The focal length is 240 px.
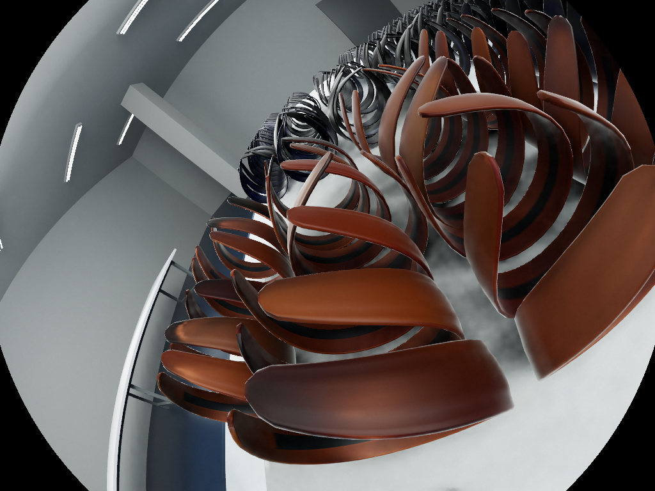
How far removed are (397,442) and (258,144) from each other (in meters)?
0.923

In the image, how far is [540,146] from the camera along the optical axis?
0.118m

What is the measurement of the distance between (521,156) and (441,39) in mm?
146

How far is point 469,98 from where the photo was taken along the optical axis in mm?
86

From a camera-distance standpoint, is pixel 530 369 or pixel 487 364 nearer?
pixel 487 364

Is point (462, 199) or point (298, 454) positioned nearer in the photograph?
point (298, 454)

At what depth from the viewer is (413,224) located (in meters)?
0.205

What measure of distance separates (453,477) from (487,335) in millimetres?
109

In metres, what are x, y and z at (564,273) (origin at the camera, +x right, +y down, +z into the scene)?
(0.071, 0.009, 0.045)

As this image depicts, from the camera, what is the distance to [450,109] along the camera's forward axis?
0.278 feet

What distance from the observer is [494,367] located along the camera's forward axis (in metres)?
0.067

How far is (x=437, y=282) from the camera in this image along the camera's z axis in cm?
19.2

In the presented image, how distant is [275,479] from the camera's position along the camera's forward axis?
0.536 feet

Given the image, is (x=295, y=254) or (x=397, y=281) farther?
(x=295, y=254)

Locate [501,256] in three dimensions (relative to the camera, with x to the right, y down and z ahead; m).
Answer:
(0.137, 0.008, 0.150)

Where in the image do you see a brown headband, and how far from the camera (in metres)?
[261, 252], 0.258 metres

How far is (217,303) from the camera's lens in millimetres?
297
